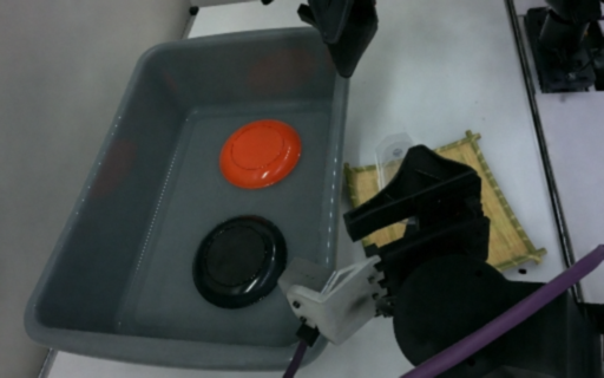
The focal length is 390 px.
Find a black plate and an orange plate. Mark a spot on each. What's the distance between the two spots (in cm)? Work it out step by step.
Black plate: at (260, 255), depth ~ 58.5 cm
Orange plate: at (254, 157), depth ~ 68.7 cm
Offset in the image plane ~ 15.5 cm
Depth offset = 68.7 - 58.5 = 10.2 cm
Distance = sqrt(offset in the image plane**2 + depth offset**2) = sqrt(15.5**2 + 10.2**2) = 18.6 cm
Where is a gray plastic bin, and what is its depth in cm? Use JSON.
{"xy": [138, 306], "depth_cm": 60.4}
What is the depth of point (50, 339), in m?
0.442
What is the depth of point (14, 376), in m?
0.560
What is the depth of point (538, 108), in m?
0.637
